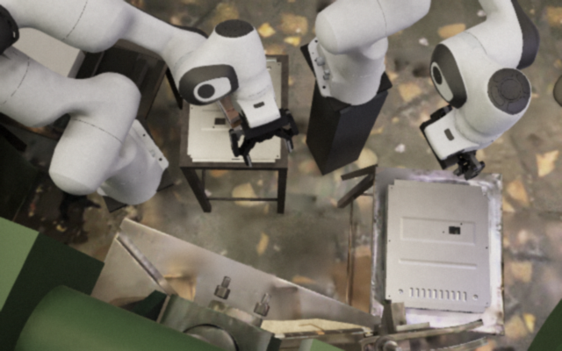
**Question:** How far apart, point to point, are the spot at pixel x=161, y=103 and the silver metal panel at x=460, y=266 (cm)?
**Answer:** 128 centimetres.

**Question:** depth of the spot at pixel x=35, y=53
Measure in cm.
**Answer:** 177 centimetres.

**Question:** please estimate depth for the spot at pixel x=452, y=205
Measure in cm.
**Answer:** 147 centimetres.

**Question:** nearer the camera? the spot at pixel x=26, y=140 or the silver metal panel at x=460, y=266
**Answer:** The silver metal panel at x=460, y=266.

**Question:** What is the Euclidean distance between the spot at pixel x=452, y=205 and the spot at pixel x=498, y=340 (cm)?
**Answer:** 80 centimetres.

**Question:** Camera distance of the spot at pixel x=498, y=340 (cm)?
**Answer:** 204 centimetres.

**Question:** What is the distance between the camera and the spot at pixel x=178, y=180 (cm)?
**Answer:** 217 centimetres.

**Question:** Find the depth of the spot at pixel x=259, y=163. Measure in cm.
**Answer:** 158 centimetres.

